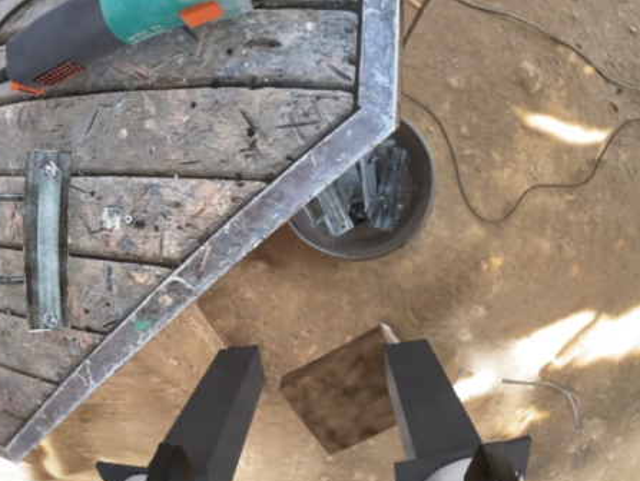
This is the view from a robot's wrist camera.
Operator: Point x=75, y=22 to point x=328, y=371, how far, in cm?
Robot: 96.5 centimeters
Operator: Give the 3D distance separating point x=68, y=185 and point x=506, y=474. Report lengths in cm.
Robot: 38.3 centimeters
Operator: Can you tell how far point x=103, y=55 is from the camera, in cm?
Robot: 26.5 centimeters
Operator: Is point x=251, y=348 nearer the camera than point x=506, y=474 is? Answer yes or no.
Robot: no
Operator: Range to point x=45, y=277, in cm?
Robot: 30.0 centimeters
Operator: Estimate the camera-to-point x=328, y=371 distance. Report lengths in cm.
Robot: 101.0 centimeters
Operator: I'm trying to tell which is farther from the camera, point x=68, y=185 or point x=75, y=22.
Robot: point x=68, y=185
